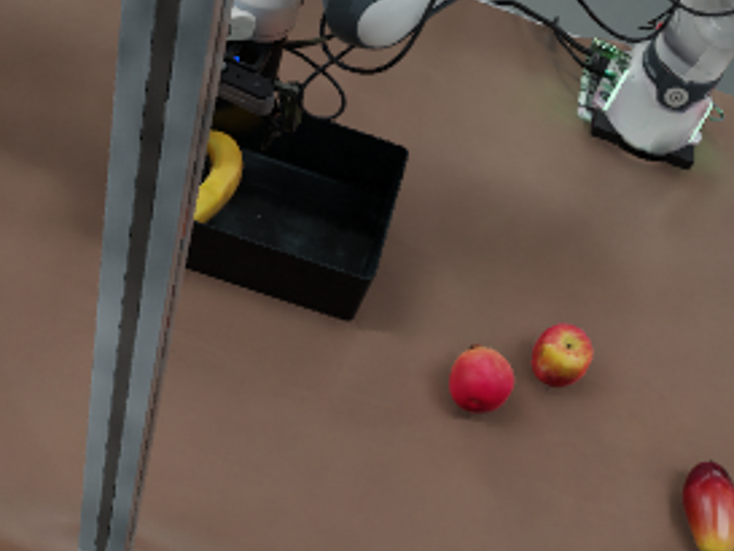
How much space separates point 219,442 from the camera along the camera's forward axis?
116.4 cm

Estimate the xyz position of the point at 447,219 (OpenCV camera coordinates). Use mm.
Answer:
(114, -78, 1461)

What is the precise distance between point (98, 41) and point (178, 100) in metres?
1.080

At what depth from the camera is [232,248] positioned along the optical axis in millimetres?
1239

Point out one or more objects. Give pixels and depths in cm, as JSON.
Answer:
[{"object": "pink red fruit", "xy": [490, 385], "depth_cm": 122.0}, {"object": "red apple", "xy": [557, 342], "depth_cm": 128.5}]

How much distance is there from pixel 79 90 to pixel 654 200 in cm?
85.8

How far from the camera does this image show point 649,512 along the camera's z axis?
1249 millimetres

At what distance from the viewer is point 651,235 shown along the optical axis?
1548 millimetres

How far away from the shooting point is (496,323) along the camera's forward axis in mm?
1368

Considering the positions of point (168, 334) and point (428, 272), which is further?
point (428, 272)

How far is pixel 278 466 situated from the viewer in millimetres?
1164

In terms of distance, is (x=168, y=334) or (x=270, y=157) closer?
(x=168, y=334)

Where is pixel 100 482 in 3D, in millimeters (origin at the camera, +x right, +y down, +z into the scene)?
(-202, 158, 797)

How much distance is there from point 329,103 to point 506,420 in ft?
1.816

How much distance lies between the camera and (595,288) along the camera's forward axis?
145.2 centimetres

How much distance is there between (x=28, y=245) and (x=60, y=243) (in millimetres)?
37

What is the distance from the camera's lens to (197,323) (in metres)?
1.252
